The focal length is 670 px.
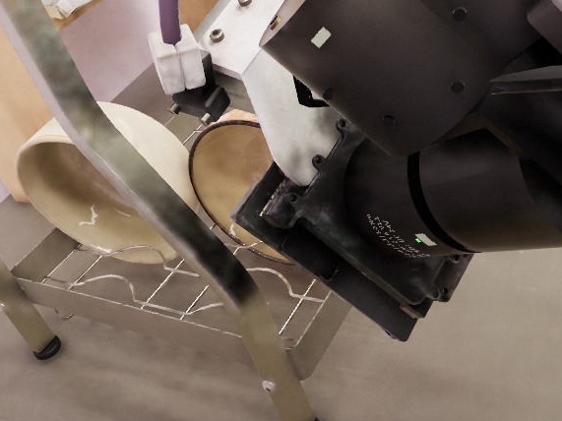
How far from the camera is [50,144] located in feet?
1.801

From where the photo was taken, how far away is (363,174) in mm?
266

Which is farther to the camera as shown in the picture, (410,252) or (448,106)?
(410,252)

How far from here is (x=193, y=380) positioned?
1.669 feet

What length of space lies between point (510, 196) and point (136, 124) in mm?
352

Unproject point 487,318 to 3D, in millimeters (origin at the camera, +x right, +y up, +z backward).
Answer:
(147, -76, -474)

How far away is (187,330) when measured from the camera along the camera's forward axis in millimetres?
449

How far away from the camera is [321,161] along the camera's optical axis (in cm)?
27.9

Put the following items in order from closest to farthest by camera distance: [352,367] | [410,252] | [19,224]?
[410,252] < [352,367] < [19,224]

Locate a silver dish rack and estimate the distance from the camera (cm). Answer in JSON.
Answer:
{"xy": [271, 358], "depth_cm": 38.7}

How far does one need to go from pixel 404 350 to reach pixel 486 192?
29.2 cm

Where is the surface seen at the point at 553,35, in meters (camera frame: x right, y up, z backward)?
(0.067, 0.043, -0.166)

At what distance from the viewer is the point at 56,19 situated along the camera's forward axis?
0.605 metres

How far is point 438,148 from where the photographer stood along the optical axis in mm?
221

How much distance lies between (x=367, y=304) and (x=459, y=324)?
0.194m

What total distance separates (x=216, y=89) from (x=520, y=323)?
0.990 feet

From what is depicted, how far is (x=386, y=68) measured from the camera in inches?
7.03

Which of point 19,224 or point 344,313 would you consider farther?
point 19,224
